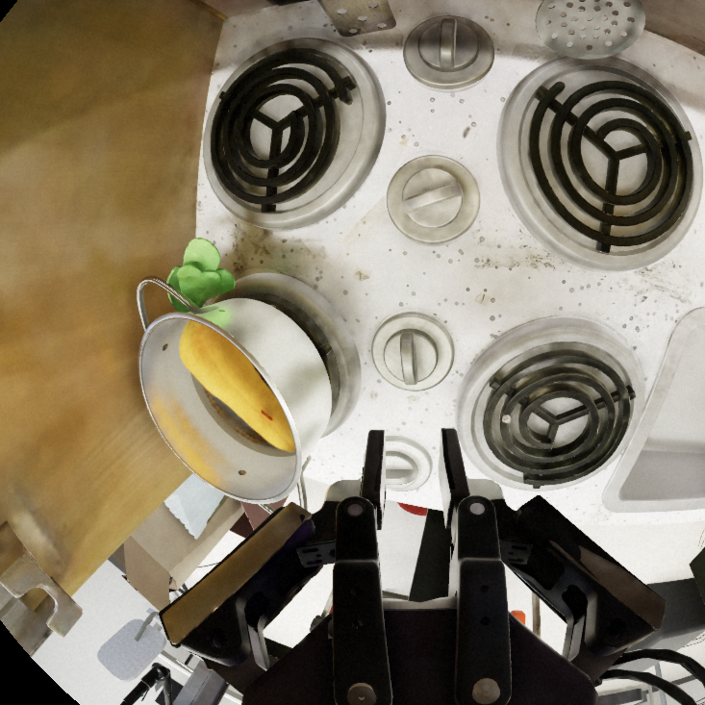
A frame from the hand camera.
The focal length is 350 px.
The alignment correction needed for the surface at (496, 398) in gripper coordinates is 5.3 cm to the right and 1.5 cm down.
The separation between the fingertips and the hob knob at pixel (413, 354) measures 7.0 cm.
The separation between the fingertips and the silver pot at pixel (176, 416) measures 18.1 cm.
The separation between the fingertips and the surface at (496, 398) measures 7.9 cm.
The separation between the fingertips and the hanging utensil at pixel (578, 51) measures 18.9 cm.
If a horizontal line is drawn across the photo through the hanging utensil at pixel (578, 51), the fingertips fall below it.
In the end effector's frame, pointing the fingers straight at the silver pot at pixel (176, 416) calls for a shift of 16.8 cm to the left and 3.9 cm down.
